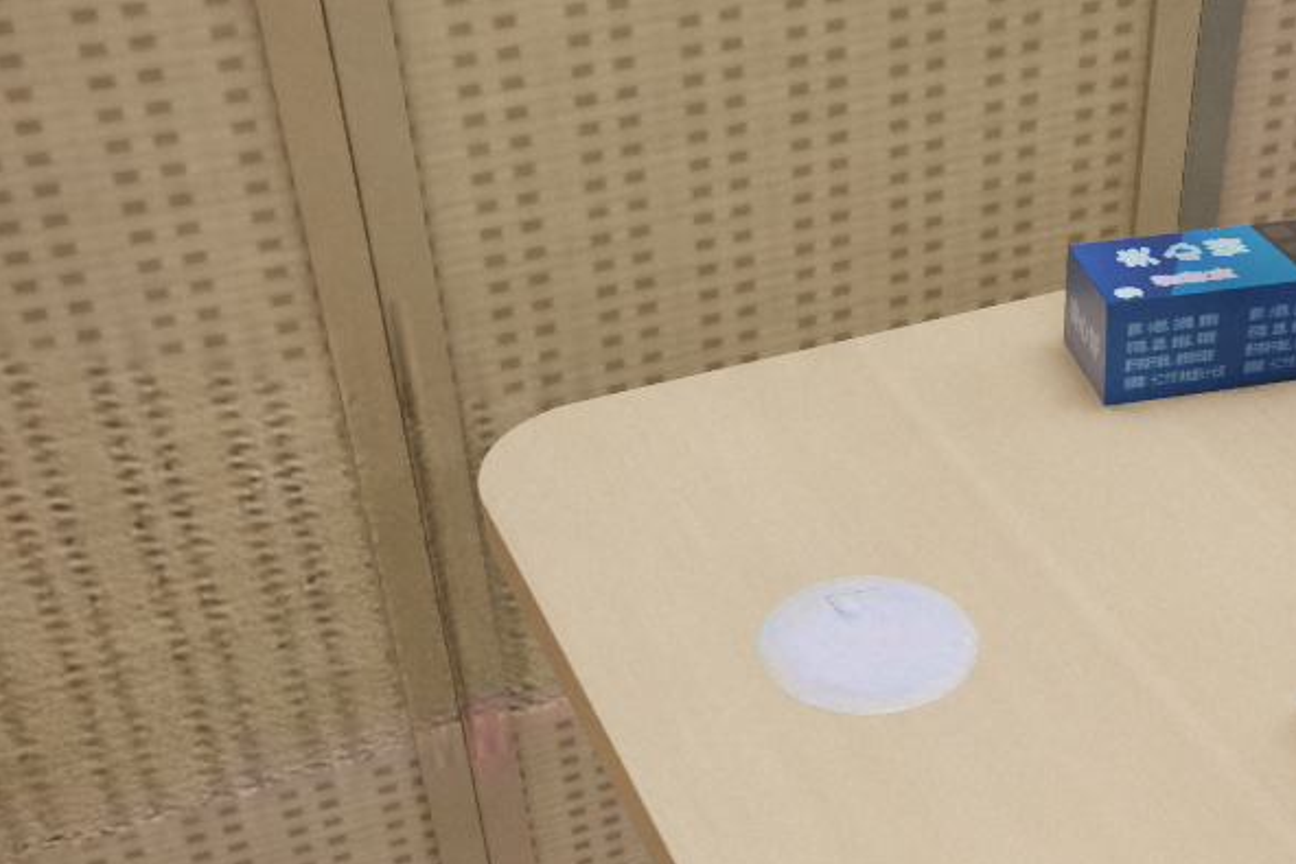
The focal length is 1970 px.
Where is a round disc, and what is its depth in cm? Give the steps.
Position in the image: (863, 661)
Edges: (755, 645), (978, 645)
Size in pixels = 978 − 755 = 223 px
Real size ≈ 7.8 cm
Distance = focal length × real size / size in pixels = 1970 × 7.8 / 223 = 68.9 cm
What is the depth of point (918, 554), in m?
0.733
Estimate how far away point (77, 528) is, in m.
1.140
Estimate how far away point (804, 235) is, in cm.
120.6
